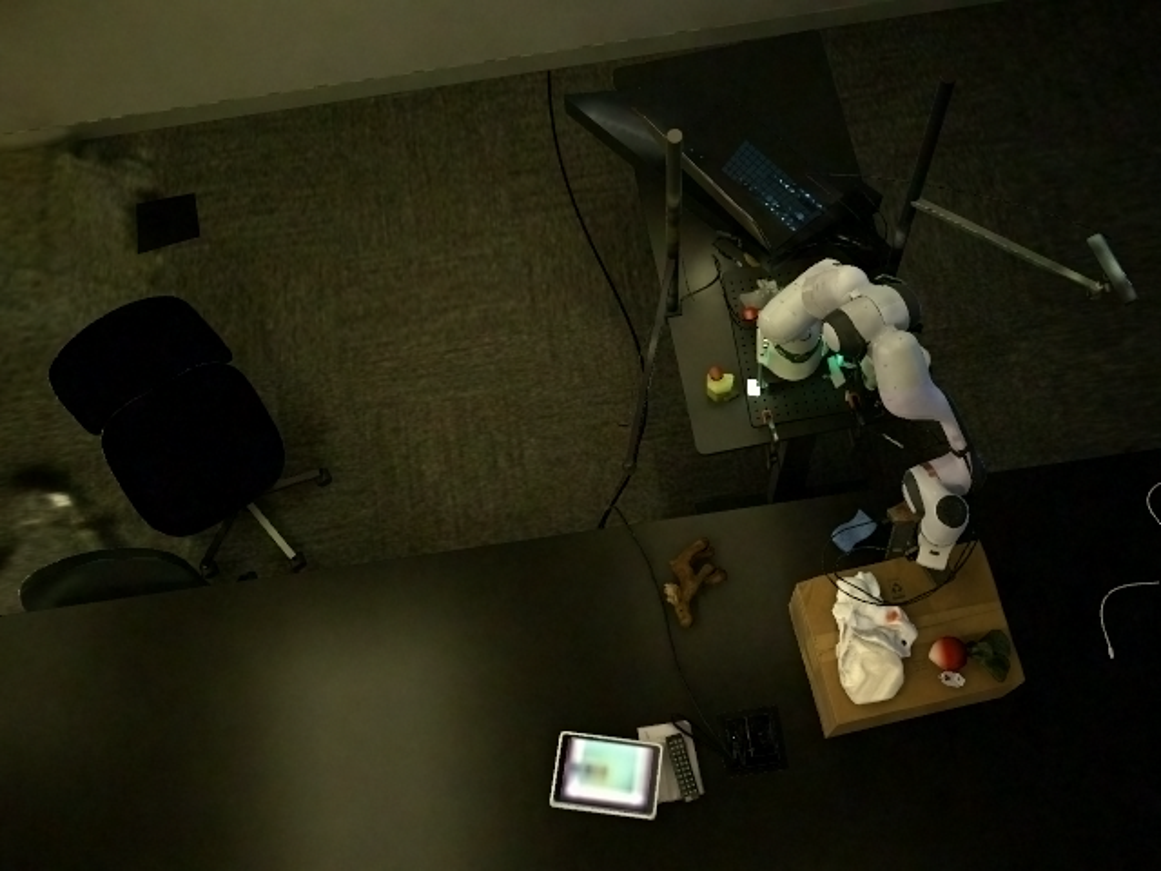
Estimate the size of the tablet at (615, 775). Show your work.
Actual span ≈ 26.1 cm
Opposite edges: (555, 768), (660, 781)
Span in the image = √((660 − 555)² + (781 − 768)²) = 106 px
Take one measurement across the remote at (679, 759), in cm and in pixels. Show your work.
Actual span ≈ 16.4 cm
Opposite edges: (672, 735), (691, 799)
Span in the image = √((691 − 672)² + (799 − 735)²) = 67 px
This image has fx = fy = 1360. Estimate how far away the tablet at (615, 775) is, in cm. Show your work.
Distance from the camera = focal length × actual span ÷ span in the image = 1360 × 26.1 ÷ 106 = 334.9 cm
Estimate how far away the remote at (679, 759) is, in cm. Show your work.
Distance from the camera = focal length × actual span ÷ span in the image = 1360 × 16.4 ÷ 67 = 332.9 cm
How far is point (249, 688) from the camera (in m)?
3.565
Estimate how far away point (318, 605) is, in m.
3.629
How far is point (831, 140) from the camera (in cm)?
381.3
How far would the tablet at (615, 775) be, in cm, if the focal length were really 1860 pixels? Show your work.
Distance from the camera = focal length × actual span ÷ span in the image = 1860 × 26.1 ÷ 106 = 458.0 cm
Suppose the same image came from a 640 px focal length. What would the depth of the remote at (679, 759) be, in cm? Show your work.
Distance from the camera = focal length × actual span ÷ span in the image = 640 × 16.4 ÷ 67 = 156.7 cm
